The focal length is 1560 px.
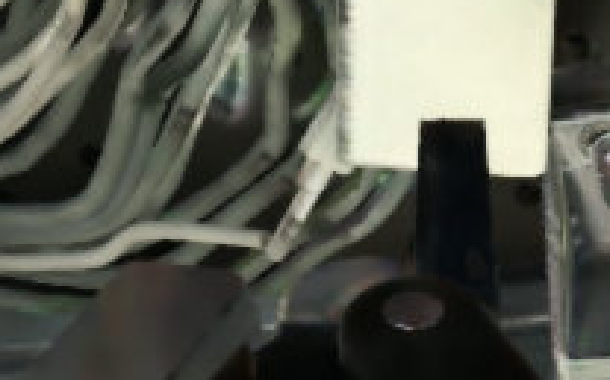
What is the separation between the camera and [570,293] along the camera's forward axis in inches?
11.69

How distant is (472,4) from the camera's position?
26.1 cm

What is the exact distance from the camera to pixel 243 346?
119mm

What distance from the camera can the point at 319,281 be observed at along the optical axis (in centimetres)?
13.7

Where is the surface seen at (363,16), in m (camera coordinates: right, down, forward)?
(0.010, -0.030, 0.265)

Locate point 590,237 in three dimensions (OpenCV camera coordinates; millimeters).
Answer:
(57, 9, 310)

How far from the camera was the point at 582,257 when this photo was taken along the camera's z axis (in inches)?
12.12

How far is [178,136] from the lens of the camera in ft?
1.003

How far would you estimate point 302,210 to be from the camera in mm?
292

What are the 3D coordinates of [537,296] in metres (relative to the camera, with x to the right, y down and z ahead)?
(0.047, 0.021, 0.312)

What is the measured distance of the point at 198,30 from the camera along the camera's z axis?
286 millimetres

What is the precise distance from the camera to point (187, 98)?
30.0 cm
